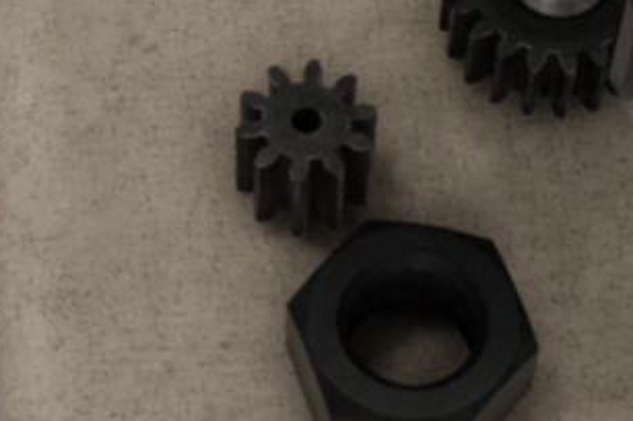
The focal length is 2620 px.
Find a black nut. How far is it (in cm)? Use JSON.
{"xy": [314, 329], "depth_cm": 53.3}
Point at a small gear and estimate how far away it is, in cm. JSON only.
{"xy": [300, 122], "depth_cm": 56.1}
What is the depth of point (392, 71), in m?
0.59
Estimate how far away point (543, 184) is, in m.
0.58
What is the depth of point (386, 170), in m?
0.58
